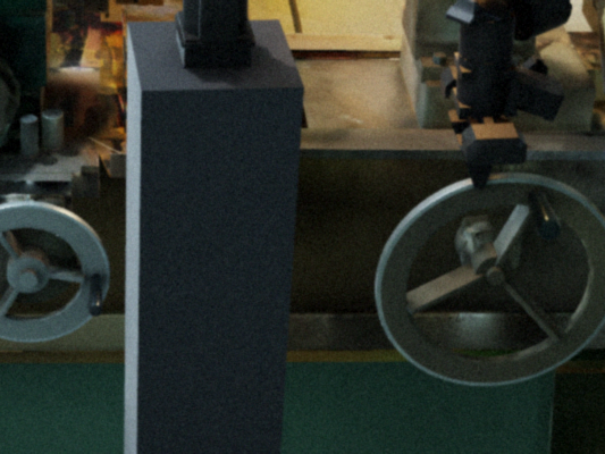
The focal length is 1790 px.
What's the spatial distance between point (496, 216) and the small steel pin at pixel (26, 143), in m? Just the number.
0.55
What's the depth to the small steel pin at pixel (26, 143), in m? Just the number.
1.92
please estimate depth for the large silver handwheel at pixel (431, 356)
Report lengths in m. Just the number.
2.04
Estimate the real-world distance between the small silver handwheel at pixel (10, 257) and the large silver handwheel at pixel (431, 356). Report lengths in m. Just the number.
0.50
